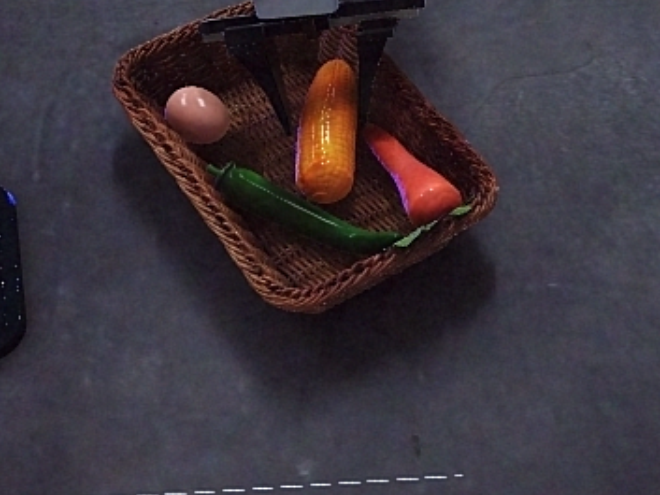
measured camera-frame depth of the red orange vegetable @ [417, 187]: 35.3 inches.
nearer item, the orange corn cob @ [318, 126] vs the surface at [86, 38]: The orange corn cob @ [318, 126].
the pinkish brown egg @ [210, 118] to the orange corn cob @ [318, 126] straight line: 3.4 inches.
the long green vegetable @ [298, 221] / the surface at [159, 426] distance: 7.0 inches.
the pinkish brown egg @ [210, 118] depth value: 38.0 inches.
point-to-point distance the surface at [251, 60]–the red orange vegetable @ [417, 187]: 6.4 inches.
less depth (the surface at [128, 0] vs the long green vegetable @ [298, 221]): The long green vegetable @ [298, 221].
